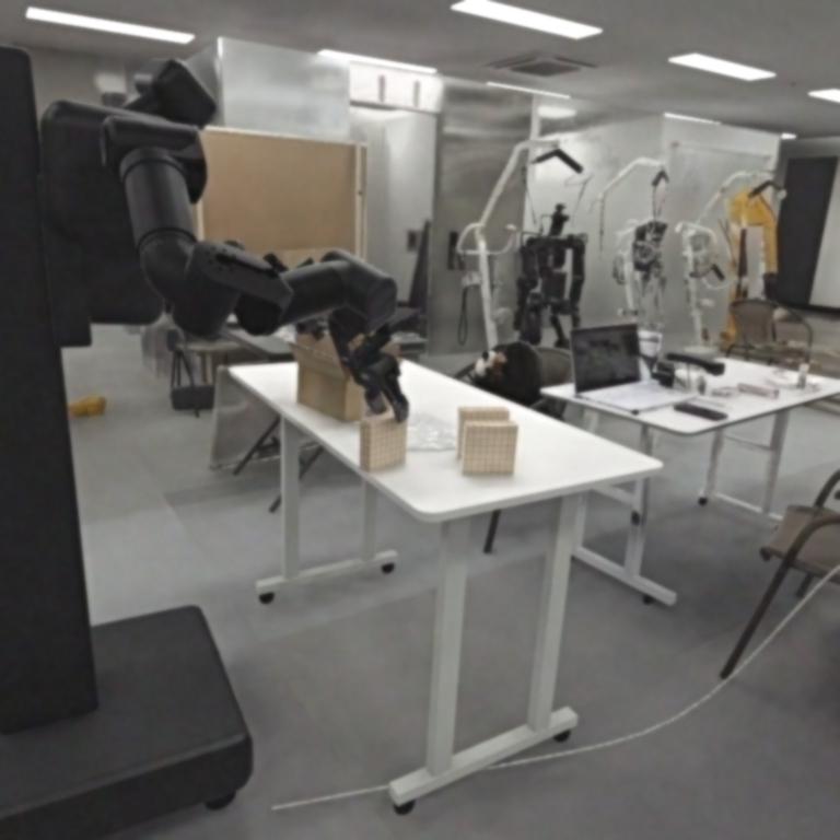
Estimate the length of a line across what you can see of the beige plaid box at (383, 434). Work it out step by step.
Real size ≈ 10.8 cm
Edge pixels: (383, 413), (383, 469)
Size in pixels = 469 - 413 = 56 px
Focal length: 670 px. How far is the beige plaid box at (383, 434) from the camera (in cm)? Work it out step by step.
Depth = focal length · real size / size in pixels = 670 · 10.8 / 56 = 129.2 cm
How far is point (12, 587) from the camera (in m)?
1.27
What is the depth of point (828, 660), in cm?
205.9
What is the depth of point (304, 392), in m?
1.70
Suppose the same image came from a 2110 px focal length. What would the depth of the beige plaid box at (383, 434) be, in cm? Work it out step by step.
Depth = focal length · real size / size in pixels = 2110 · 10.8 / 56 = 406.9 cm
